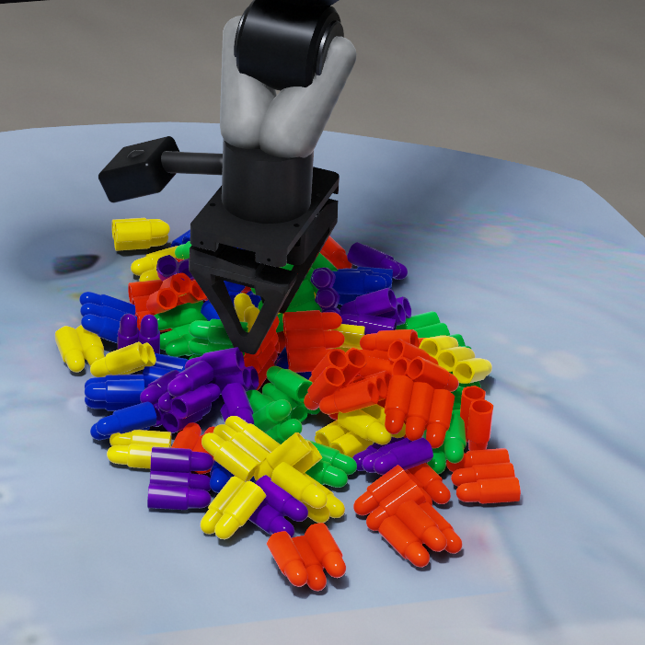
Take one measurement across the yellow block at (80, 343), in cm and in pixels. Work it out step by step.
Real span ≈ 2.9 cm
Edge pixels: (60, 355), (97, 335)
Span in pixels = √((97 − 60)² + (355 − 335)²) = 42 px
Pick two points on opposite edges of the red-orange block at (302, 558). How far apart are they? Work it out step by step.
Real span ≈ 3.8 cm
Edge pixels: (280, 571), (334, 541)
Span in pixels = √((334 − 280)² + (571 − 541)²) = 62 px
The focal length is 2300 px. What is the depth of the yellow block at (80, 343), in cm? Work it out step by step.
Distance from the camera = focal length × real span ÷ span in pixels = 2300 × 2.9 ÷ 42 = 158.8 cm
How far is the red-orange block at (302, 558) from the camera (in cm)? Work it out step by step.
Distance from the camera = focal length × real span ÷ span in pixels = 2300 × 3.8 ÷ 62 = 141.0 cm
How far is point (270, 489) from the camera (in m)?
1.41
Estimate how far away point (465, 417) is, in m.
1.47
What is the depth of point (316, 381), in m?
1.47
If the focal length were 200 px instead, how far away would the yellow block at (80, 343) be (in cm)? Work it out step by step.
Distance from the camera = focal length × real span ÷ span in pixels = 200 × 2.9 ÷ 42 = 13.8 cm
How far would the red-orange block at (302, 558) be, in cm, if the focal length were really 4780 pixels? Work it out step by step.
Distance from the camera = focal length × real span ÷ span in pixels = 4780 × 3.8 ÷ 62 = 293.0 cm
